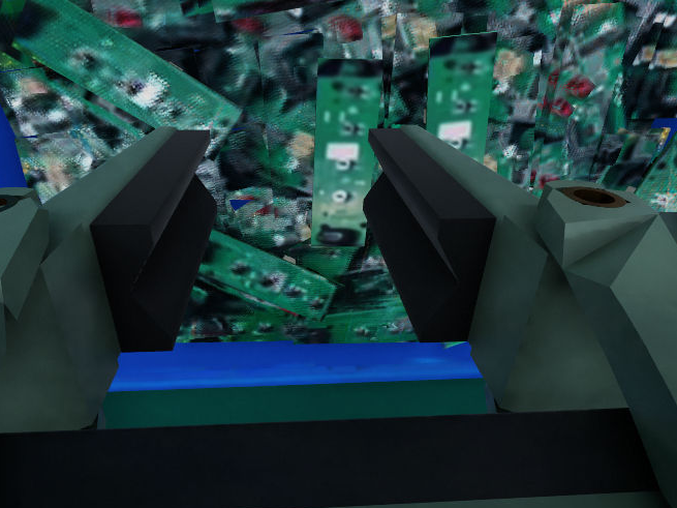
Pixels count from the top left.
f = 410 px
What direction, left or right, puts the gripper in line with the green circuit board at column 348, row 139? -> Right.
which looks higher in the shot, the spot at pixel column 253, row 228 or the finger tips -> The finger tips.
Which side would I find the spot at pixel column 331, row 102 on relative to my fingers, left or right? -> Right.
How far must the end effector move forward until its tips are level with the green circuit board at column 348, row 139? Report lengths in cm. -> ~7.3 cm.
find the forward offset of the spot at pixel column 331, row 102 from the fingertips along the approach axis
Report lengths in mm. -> ~73 mm.
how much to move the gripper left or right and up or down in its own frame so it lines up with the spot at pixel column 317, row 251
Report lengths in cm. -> Right by 1.5 cm / down by 7.2 cm.
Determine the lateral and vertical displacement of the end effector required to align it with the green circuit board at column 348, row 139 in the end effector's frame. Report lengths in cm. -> Right by 2.6 cm / down by 1.2 cm.
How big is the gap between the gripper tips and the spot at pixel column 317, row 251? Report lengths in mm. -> ~110 mm.
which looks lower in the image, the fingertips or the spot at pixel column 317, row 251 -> The spot at pixel column 317, row 251.
